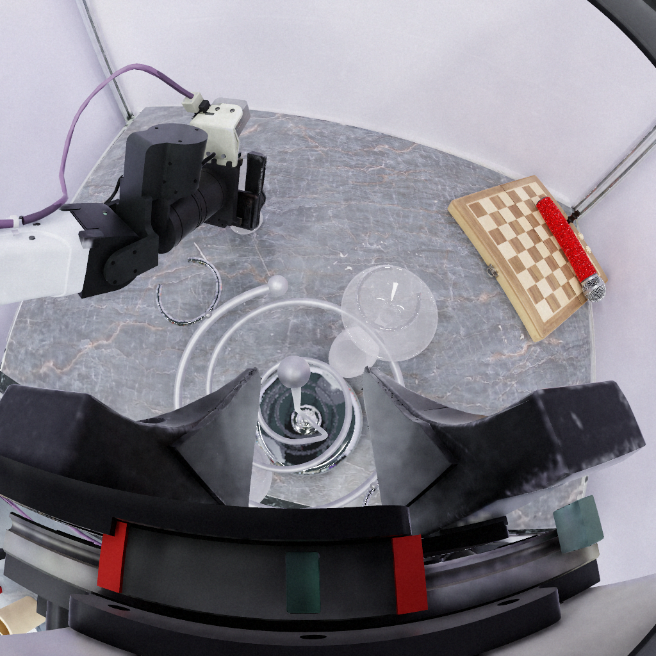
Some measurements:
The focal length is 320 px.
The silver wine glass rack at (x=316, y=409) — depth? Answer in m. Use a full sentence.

The photo places the silver wine glass rack at (x=316, y=409) at a depth of 0.404 m.

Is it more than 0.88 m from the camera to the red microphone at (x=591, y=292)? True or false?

false

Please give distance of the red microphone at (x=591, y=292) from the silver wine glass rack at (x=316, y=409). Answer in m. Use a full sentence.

Going straight from the red microphone at (x=591, y=292) to the silver wine glass rack at (x=316, y=409) covers 0.535 m.

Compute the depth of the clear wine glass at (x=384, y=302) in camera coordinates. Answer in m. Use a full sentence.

The photo places the clear wine glass at (x=384, y=302) at a depth of 0.219 m.

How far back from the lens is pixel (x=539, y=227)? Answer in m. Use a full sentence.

From where the picture was taken, pixel (x=539, y=227) is about 0.528 m away.

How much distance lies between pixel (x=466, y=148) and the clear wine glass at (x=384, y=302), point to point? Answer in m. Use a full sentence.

Pixel (x=466, y=148) and the clear wine glass at (x=384, y=302) are 0.609 m apart.

